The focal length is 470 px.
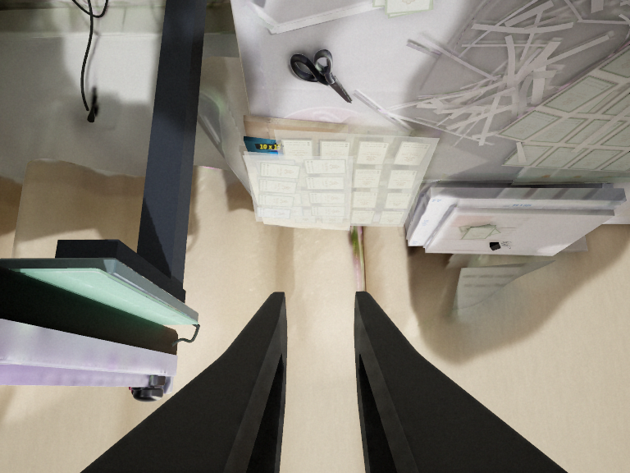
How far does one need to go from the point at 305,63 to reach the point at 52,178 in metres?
0.778

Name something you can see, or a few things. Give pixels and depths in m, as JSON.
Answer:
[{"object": "uncut card sheets", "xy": [589, 101], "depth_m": 0.584}, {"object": "paper ream", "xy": [432, 203], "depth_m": 0.797}]

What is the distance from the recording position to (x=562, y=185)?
0.845m

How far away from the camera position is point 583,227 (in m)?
0.851

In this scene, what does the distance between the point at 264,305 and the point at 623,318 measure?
3.715ft

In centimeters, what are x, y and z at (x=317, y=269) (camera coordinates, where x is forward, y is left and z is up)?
(101.2, -0.6, -7.2)

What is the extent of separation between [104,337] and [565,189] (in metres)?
0.728

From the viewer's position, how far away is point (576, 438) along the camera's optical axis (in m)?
0.947

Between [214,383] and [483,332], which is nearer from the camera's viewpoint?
[214,383]

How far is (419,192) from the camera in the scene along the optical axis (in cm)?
84.0

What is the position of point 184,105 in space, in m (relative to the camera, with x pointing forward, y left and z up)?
(0.643, 0.179, 0.179)

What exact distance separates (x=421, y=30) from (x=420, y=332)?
670 millimetres

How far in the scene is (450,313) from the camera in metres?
1.032

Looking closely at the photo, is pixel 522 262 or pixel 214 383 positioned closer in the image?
pixel 214 383

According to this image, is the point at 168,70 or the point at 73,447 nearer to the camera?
the point at 168,70

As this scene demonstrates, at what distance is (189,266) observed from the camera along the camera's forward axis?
3.251ft

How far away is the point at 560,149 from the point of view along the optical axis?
70.1 centimetres

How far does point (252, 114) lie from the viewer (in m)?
0.631
